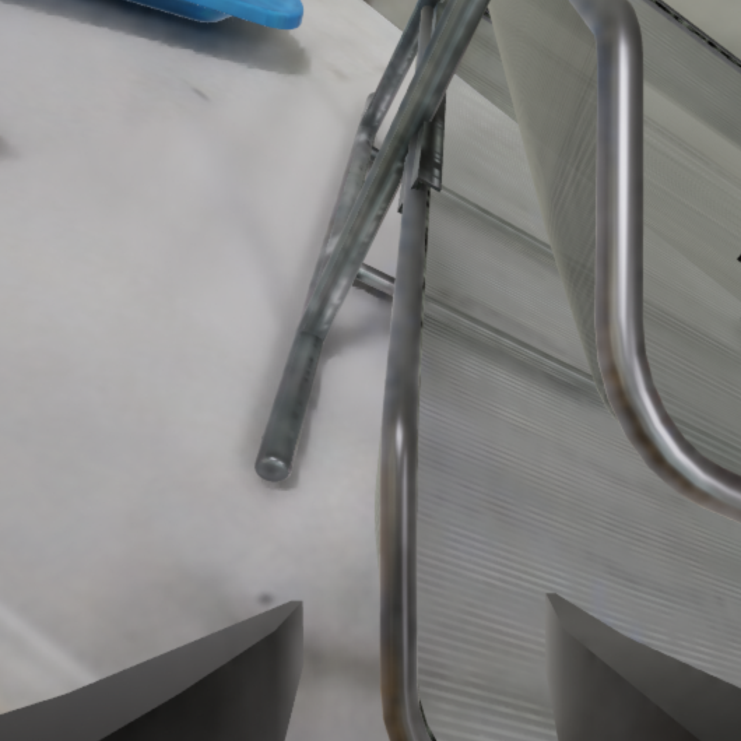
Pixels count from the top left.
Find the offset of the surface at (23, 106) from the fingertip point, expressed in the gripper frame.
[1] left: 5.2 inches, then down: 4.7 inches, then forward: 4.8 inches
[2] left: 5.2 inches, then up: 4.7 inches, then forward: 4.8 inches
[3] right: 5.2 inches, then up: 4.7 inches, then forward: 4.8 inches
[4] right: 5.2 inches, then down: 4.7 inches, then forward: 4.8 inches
[2] left: 5.2 inches, then up: 4.7 inches, then forward: 4.8 inches
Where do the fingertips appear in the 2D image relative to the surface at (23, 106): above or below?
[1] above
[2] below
[2] below
